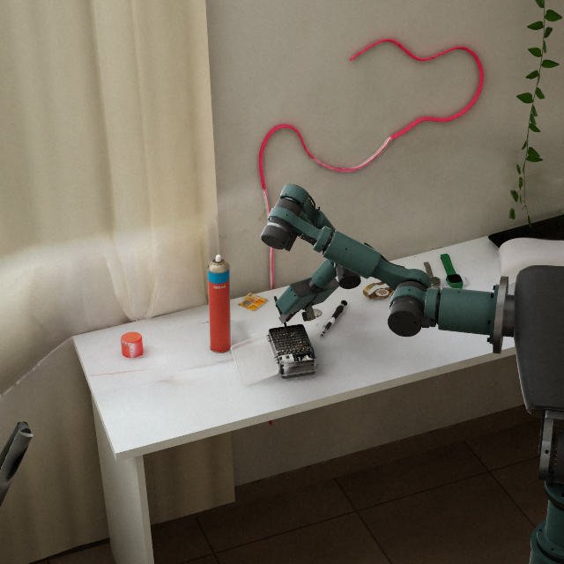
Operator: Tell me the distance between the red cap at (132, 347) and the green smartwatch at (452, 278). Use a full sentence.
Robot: The real-world distance between the red cap at (132, 347) and the green smartwatch at (452, 278) is approximately 3.0 ft.
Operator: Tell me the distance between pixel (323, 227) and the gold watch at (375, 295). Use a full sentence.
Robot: The real-world distance between pixel (323, 227) and the gold watch at (375, 295) is approximately 2.3 ft.
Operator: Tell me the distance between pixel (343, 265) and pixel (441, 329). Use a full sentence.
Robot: The real-world distance between pixel (343, 265) and pixel (441, 329) is approximately 0.8 ft.
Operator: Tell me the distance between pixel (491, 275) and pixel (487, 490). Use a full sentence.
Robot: The real-world distance between pixel (491, 275) and pixel (487, 490) is approximately 2.5 ft.
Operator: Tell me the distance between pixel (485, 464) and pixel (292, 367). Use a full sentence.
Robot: The real-world distance between pixel (485, 464) and pixel (292, 367) is approximately 3.7 ft.
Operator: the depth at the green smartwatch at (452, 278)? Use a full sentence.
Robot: From where the picture was taken, the green smartwatch at (452, 278) is about 11.9 ft away.
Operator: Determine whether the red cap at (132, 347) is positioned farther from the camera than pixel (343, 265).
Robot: Yes
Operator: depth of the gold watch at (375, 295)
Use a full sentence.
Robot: The photo places the gold watch at (375, 295) at a depth of 11.8 ft.
